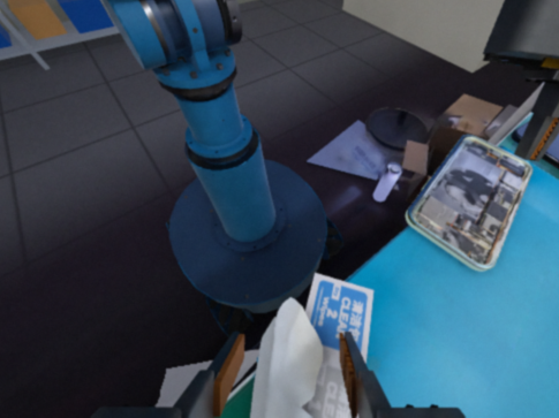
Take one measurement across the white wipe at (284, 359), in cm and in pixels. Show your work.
Physical size ~ 3.9 cm
Edges: (259, 355), (320, 365)
Size in the image = sqrt((320 - 259)**2 + (365 - 355)**2) = 62 px
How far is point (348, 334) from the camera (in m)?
0.135
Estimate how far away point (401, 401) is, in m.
0.137
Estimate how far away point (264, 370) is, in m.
0.142
